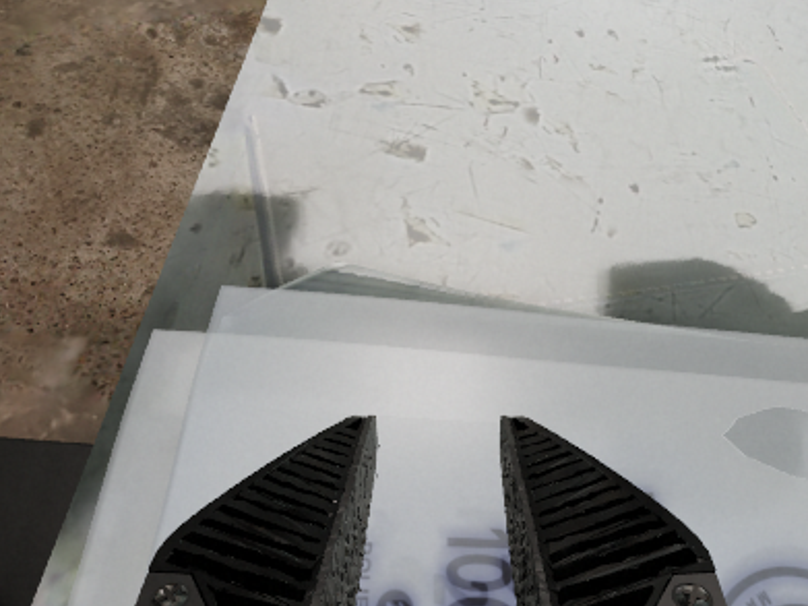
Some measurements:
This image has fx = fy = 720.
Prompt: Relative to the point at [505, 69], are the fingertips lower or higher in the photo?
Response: Lower.

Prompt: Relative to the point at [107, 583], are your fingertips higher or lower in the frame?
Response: Higher.

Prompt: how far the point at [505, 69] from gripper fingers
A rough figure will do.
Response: 38 centimetres.

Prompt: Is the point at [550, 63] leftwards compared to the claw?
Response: No.

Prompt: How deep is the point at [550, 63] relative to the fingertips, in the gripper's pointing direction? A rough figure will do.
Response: 39 centimetres.

